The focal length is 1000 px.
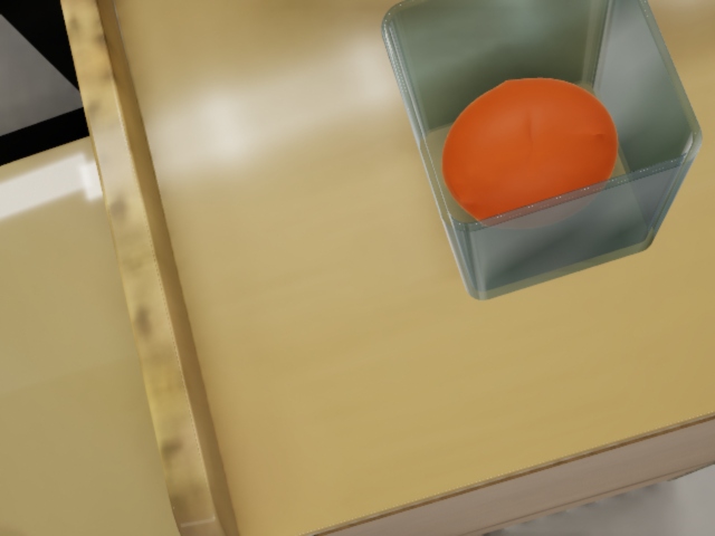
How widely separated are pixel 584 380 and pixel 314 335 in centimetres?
8.0

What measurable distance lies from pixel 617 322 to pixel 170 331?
0.13 m

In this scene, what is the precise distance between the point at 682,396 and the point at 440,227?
0.08 m

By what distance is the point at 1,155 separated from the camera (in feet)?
4.78

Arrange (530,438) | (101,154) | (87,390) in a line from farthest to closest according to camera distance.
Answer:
(87,390) > (101,154) > (530,438)

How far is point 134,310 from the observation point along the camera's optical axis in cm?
29.2

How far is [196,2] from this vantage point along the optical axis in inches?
13.24

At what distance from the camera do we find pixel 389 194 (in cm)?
30.8

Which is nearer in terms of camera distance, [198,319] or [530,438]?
[530,438]

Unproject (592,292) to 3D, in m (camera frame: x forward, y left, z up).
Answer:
(0.290, -0.068, -0.007)

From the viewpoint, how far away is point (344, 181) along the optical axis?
31.1 cm

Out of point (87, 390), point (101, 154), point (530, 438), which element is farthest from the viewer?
point (87, 390)

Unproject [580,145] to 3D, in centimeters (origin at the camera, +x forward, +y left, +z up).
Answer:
(27.0, -6.0, 3.3)

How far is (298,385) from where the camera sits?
29.7 cm

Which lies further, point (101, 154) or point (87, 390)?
point (87, 390)

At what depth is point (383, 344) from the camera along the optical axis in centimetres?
29.6

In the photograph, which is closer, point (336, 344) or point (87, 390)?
point (336, 344)

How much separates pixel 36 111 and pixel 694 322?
137.6 centimetres

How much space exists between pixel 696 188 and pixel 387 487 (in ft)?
0.41

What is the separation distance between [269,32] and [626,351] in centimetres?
15.2

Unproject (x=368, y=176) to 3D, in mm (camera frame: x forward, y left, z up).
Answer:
(310, -3, 28)

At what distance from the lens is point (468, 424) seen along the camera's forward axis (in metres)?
0.29

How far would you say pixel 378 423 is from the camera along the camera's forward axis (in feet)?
0.95
